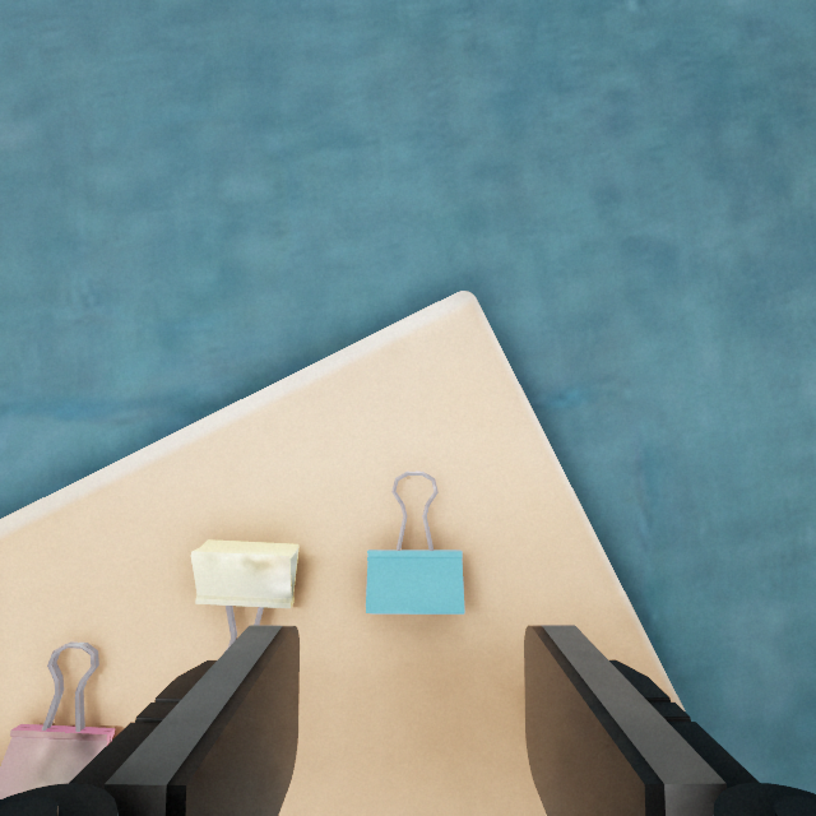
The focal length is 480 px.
[INFO] alignment offset from the gripper axis to the point at 378,499: Left by 9 millimetres; up by 22 millimetres
[INFO] lateral correction for the point at 269,598: Left
[INFO] the binder clip at pixel 444,594/the point at 79,584 closer to jaws: The binder clip at pixel 444,594
[INFO] jaw tips to the point at 269,598 forward along the tool axis: 59 millimetres
[INFO] end effector approach distance the point at 378,499: 65 millimetres
